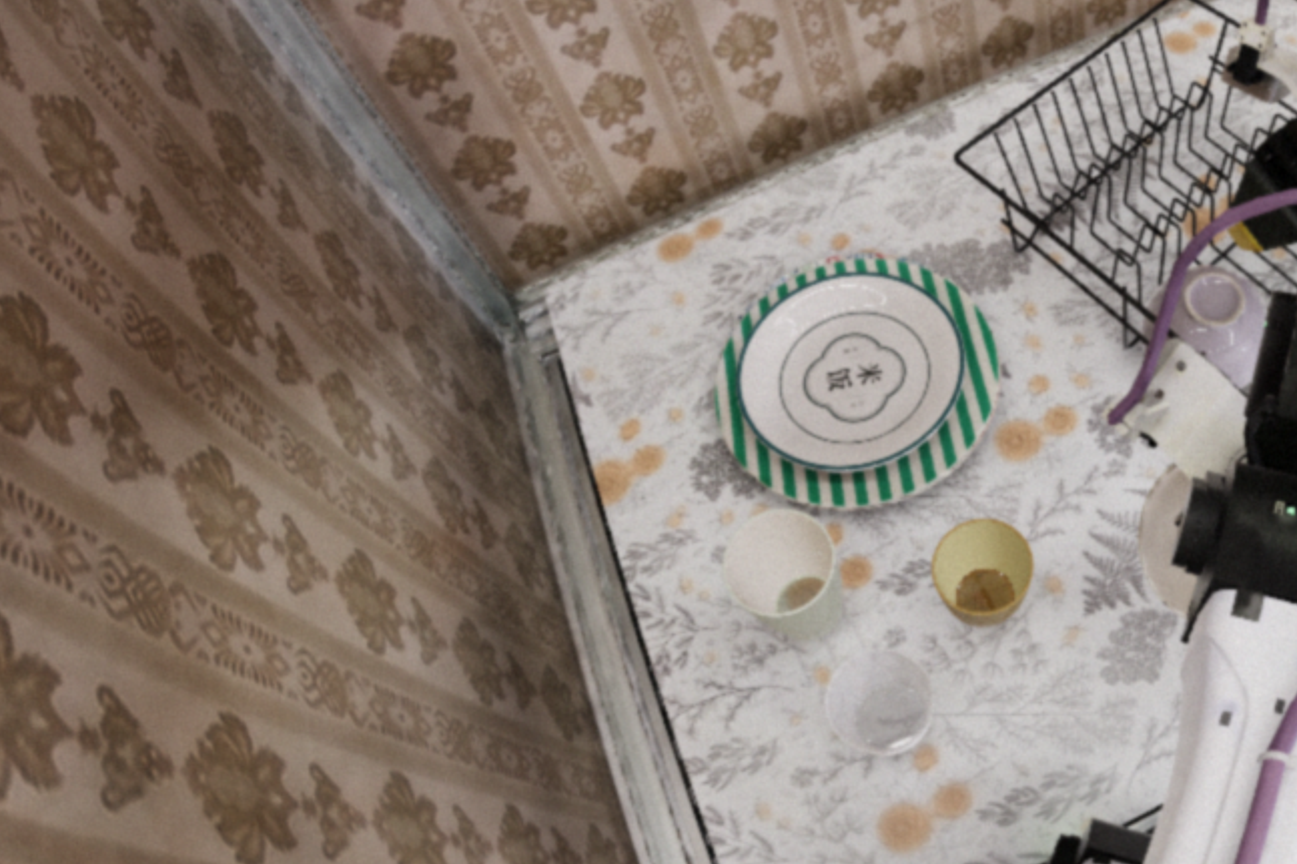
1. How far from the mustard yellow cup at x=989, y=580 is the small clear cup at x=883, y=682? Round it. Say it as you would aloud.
twelve centimetres
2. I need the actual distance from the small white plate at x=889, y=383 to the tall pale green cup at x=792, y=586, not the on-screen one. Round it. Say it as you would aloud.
nineteen centimetres
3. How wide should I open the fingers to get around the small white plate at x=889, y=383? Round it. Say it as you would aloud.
twenty centimetres
